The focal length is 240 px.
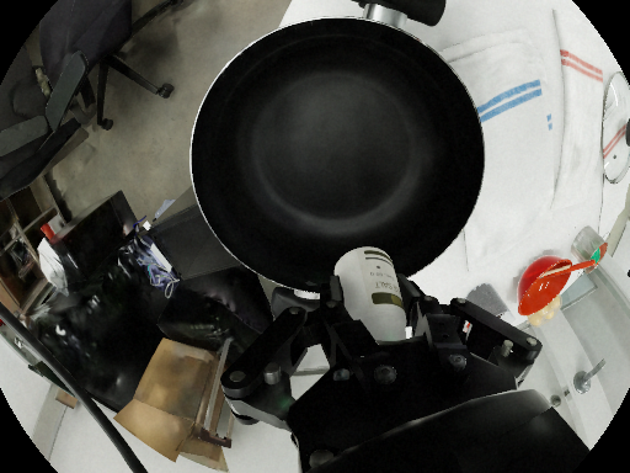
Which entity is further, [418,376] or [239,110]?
[239,110]

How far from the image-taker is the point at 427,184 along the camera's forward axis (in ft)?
0.845

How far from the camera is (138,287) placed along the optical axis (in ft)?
3.229

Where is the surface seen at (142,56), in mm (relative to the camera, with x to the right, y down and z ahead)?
(-760, -792, 648)

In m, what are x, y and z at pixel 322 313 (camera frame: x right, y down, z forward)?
(0.004, 0.037, 0.112)

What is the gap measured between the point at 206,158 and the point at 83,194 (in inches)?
64.55

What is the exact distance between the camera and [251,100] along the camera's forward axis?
21.6 cm

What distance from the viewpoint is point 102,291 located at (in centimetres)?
75.6

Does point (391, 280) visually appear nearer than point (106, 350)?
Yes

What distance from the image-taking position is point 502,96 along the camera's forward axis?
20.0 cm

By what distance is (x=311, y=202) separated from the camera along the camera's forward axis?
0.966 ft

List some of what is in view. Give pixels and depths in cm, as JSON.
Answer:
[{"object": "desk chair", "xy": [62, 136], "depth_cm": 41.5}, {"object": "white towel", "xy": [567, 192], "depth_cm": 25.4}, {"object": "white salt shaker", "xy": [362, 293], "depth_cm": 13.1}, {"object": "red bowl", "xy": [535, 290], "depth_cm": 38.2}]

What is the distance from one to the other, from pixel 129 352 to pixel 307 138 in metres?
1.224

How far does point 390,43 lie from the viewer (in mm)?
136

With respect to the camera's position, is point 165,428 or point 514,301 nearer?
point 514,301

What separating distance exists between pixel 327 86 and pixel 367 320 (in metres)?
0.222

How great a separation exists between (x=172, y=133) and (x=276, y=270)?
994mm

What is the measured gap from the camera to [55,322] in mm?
478
